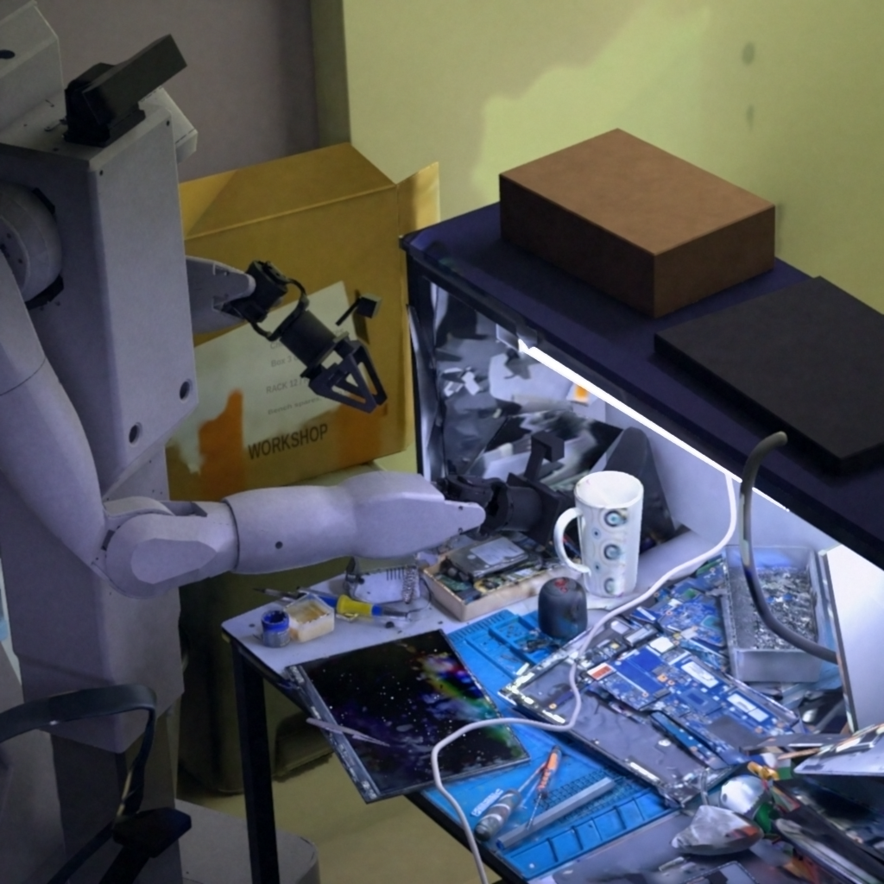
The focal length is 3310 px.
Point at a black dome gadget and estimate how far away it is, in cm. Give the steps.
Pixel: (571, 601)
Edges: (562, 576), (562, 639)
Size in the image = 639 - 576 = 63 px
Actual size: about 8.2 cm
Distance from the camera = focal length * actual size / size in the image = 3310 * 8.2 / 63 = 430.8 cm
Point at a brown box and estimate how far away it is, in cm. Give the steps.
Pixel: (691, 224)
Edges: (517, 165), (750, 278)
Size in the image = sqrt((750 - 517)^2 + (278 - 165)^2) = 259 px
Actual size: about 33.5 cm
Distance from the camera = focal length * actual size / size in the image = 3310 * 33.5 / 259 = 428.1 cm
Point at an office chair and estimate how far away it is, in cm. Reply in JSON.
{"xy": [129, 826], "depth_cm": 427.4}
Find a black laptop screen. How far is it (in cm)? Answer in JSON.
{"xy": [419, 693], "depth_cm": 416.3}
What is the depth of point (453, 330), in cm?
431.1
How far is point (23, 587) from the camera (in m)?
4.32
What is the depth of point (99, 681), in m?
4.35
